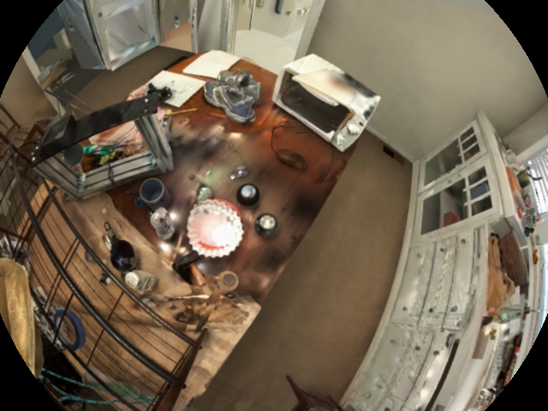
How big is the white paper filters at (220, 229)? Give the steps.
Real size ~ 15.1 cm
Endpoints: (186, 226), (244, 232)
Apparent size = sqrt((244 - 186)**2 + (232 - 226)**2) = 58 px
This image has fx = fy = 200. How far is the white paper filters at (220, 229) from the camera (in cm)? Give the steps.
Distance = focal length * real size / apparent size = 200 * 15.1 / 58 = 52.1 cm
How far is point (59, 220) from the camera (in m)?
0.446
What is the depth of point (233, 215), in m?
0.530
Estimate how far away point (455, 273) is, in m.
0.837
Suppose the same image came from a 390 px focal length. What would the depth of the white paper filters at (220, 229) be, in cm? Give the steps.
Distance = focal length * real size / apparent size = 390 * 15.1 / 58 = 101.5 cm
